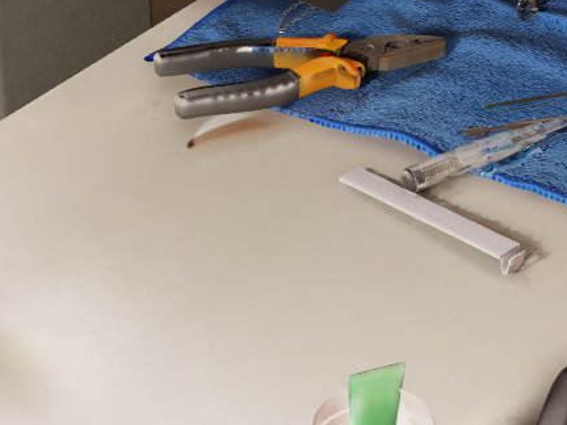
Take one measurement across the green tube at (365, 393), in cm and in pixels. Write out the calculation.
True size ≈ 2.0 cm
Opposite edges: (347, 393), (399, 393)
Apparent size = 399 − 347 = 52 px
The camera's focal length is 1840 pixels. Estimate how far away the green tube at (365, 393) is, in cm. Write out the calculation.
Distance = focal length × true size / apparent size = 1840 × 2.0 / 52 = 70.8 cm
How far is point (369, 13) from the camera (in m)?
1.054
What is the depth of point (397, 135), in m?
0.933
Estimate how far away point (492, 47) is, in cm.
101.8
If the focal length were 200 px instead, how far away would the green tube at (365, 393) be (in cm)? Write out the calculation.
Distance = focal length × true size / apparent size = 200 × 2.0 / 52 = 7.7 cm
